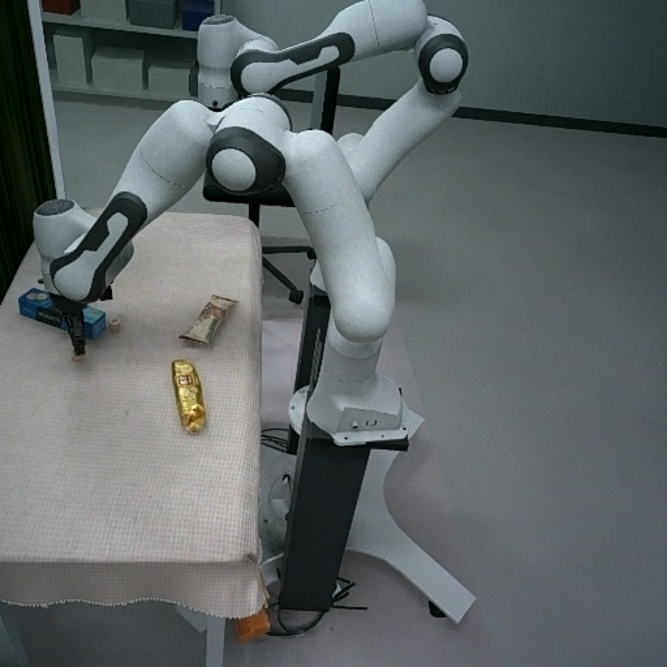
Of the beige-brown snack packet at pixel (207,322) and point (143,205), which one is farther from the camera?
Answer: beige-brown snack packet at pixel (207,322)
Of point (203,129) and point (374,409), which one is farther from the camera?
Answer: point (374,409)
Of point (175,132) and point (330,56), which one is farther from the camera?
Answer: point (330,56)
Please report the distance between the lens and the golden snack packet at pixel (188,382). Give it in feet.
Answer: 4.4
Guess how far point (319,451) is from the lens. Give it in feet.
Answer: 4.4
